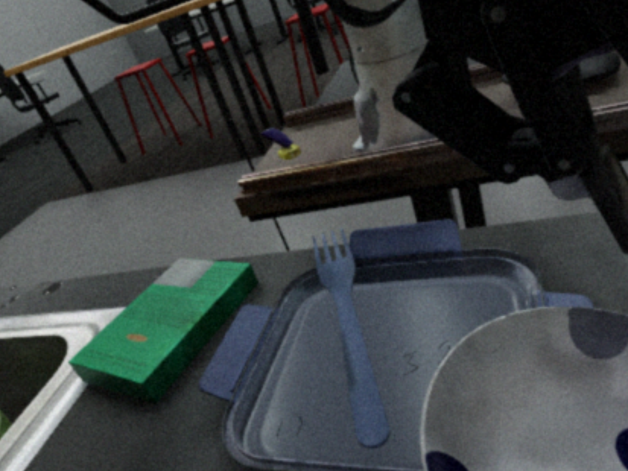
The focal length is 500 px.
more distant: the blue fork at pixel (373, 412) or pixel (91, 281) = Pixel (91, 281)
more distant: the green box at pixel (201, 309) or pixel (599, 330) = The green box at pixel (201, 309)
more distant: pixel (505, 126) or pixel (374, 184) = Pixel (374, 184)
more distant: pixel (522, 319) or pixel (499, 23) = Pixel (522, 319)
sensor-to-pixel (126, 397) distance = 347 mm
